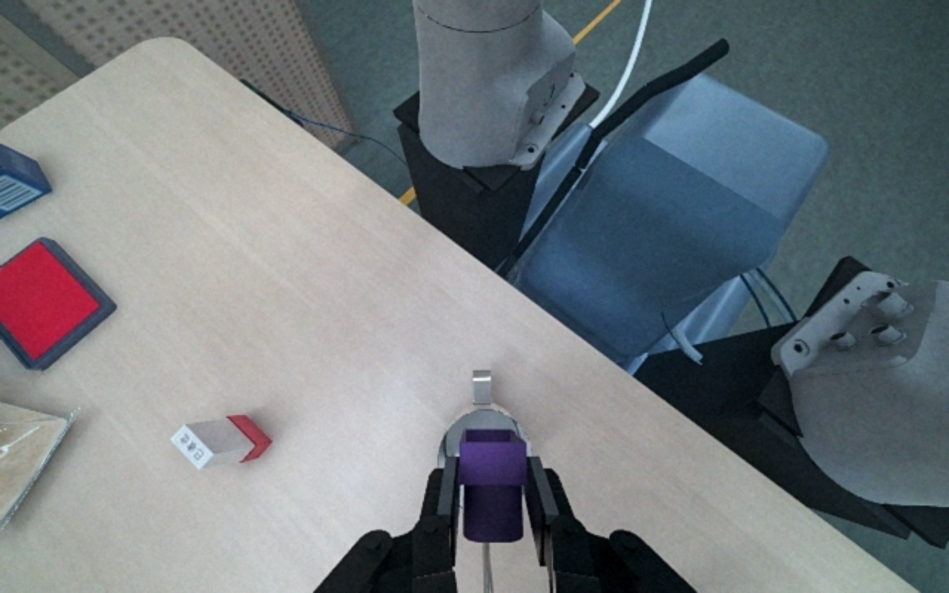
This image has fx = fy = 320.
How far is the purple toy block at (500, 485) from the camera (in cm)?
15.2
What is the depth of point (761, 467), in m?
0.362
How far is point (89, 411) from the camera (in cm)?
29.5
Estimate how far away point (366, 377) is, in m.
0.306
